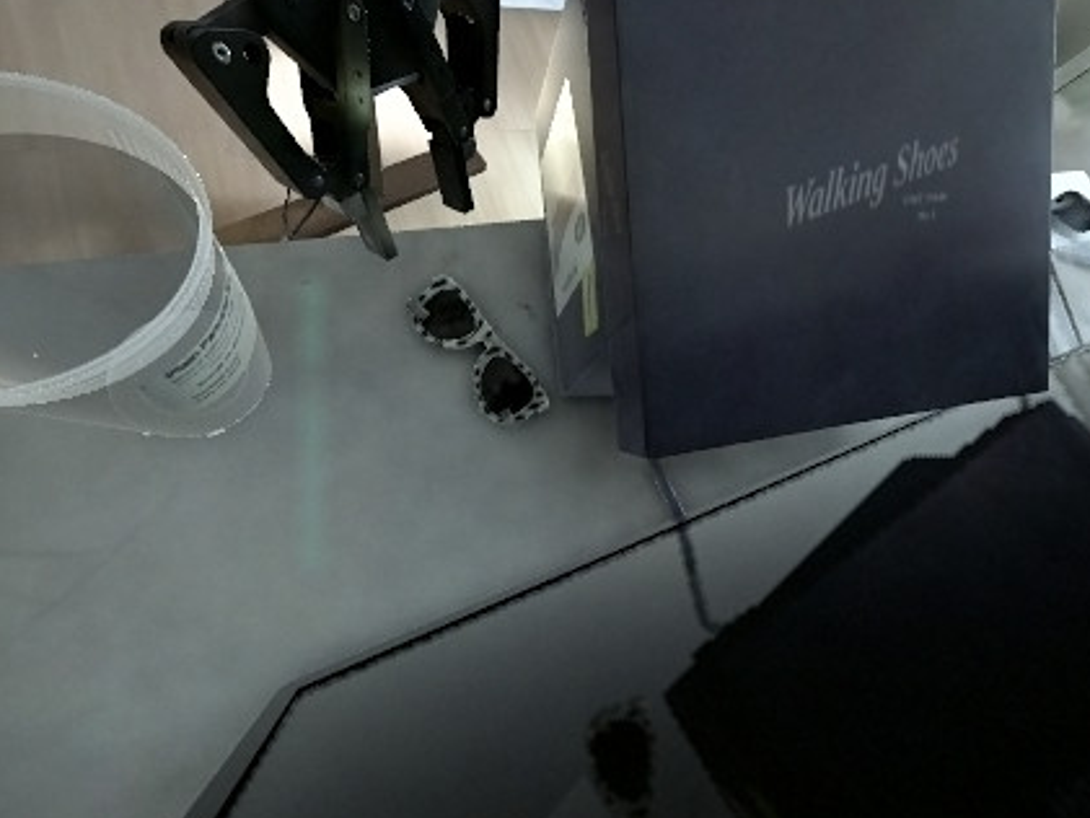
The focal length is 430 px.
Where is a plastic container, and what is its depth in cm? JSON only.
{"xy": [63, 254], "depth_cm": 19.7}
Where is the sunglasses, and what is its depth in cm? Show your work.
Pixel: (508, 389)
Opposite edges: (424, 291), (527, 416)
Apparent size = √((527 - 424)² + (416 - 291)²) = 162 px
Physical size ≈ 11.5 cm
Distance = focal length · physical size / apparent size = 430 · 11.5 / 162 = 30.5 cm
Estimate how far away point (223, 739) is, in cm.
21.5
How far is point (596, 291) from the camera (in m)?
0.249
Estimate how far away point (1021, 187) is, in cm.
27.3
